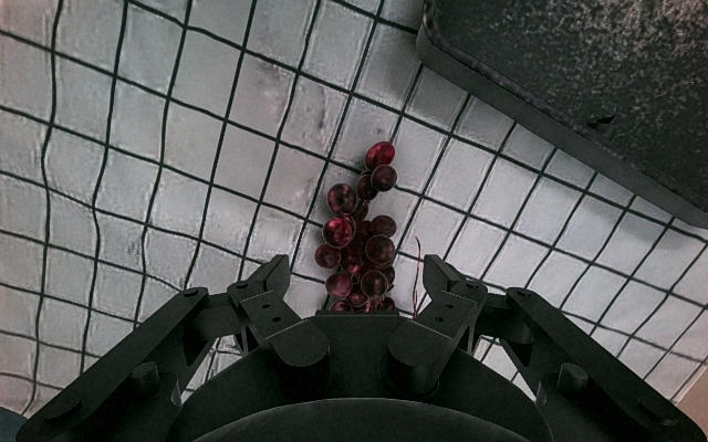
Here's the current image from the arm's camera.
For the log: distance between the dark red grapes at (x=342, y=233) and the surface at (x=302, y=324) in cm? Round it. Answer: 8 centimetres
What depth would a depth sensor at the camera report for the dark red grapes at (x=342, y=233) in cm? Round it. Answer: 14 centimetres
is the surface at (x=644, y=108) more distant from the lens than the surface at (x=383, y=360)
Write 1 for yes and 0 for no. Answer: 1
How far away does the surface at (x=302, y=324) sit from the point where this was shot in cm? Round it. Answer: 6 centimetres
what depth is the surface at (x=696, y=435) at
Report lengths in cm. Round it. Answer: 4 centimetres
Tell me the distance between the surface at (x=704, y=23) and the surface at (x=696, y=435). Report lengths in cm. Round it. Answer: 25 centimetres
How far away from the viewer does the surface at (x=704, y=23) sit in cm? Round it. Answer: 15 centimetres
